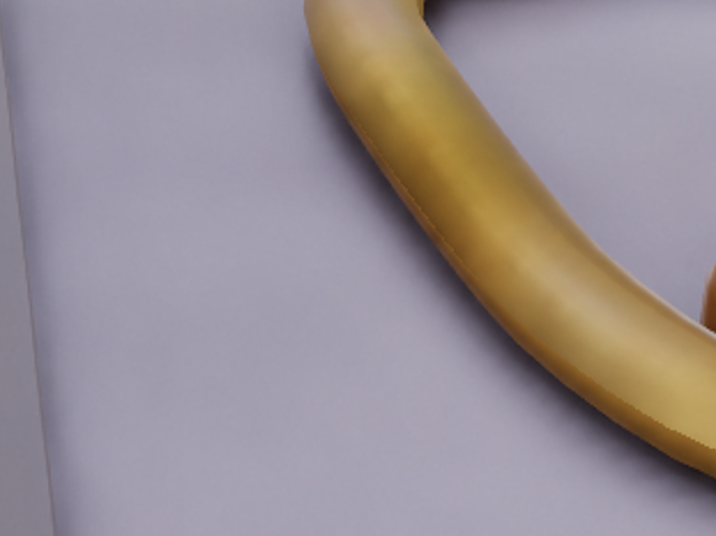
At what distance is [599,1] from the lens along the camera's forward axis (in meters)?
0.546

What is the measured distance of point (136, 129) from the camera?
0.523 m

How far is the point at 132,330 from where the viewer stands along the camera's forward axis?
1.636 ft

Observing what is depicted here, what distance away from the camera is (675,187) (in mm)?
522

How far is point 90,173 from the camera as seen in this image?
20.35 inches

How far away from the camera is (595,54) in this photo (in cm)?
53.8

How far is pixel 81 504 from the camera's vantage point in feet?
1.571

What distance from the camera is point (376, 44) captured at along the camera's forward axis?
1.703 feet
